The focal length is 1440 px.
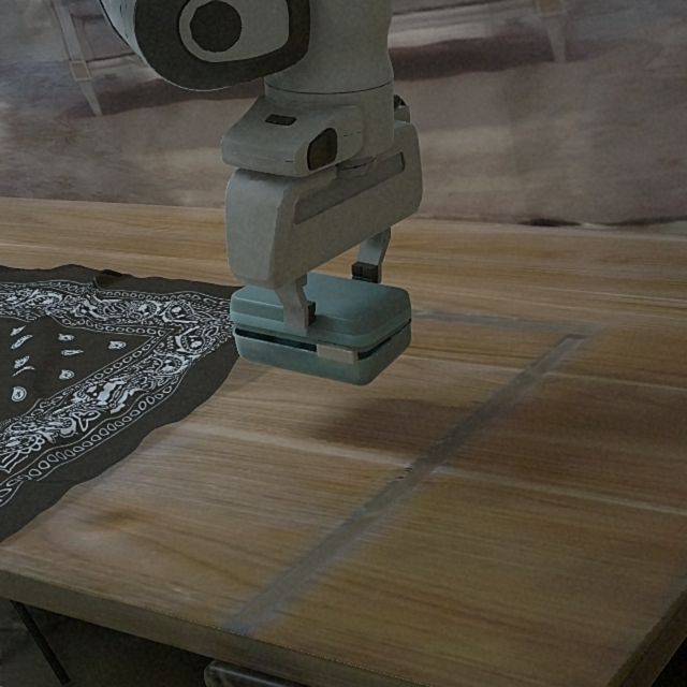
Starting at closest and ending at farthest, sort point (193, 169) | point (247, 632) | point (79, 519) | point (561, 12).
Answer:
point (247, 632) → point (79, 519) → point (561, 12) → point (193, 169)

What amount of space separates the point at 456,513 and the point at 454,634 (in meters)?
0.142

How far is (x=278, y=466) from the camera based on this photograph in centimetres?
103.9

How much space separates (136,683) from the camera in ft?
7.786

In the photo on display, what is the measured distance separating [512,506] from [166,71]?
356 mm

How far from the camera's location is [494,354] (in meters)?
1.181

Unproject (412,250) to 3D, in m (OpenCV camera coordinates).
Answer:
(0.071, -0.095, 1.473)

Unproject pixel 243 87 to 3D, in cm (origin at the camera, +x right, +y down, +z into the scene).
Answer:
(-11.4, -29.0, 162.8)

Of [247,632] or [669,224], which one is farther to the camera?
[669,224]

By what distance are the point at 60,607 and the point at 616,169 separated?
756 millimetres

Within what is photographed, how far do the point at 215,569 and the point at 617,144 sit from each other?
702 millimetres

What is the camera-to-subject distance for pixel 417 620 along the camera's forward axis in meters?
0.823

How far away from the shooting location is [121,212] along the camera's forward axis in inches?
70.13

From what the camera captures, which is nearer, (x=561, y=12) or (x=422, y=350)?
(x=422, y=350)

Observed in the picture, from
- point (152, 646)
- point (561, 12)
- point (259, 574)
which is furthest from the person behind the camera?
point (152, 646)

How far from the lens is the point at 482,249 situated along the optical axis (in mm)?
1445

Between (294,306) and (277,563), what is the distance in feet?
0.615

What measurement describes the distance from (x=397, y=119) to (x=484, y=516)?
31.2 cm

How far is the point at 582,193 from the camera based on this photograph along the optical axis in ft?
4.781

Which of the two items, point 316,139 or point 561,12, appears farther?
point 561,12

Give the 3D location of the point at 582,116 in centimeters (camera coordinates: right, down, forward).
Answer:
(23.7, -22.5, 142.3)

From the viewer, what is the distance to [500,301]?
1298 mm

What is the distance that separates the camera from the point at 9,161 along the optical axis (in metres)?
1.905
